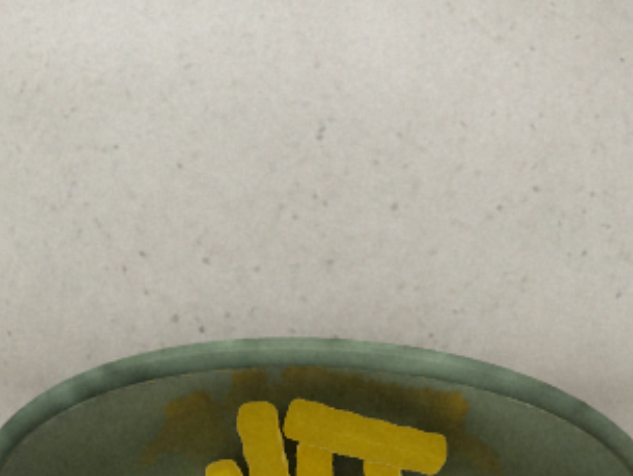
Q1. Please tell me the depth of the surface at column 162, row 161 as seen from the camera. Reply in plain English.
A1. The depth is 15.0 centimetres.

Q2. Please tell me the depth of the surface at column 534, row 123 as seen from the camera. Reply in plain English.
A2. The depth is 14.7 centimetres.

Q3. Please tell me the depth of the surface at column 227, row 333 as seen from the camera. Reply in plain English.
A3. The depth is 15.5 centimetres.

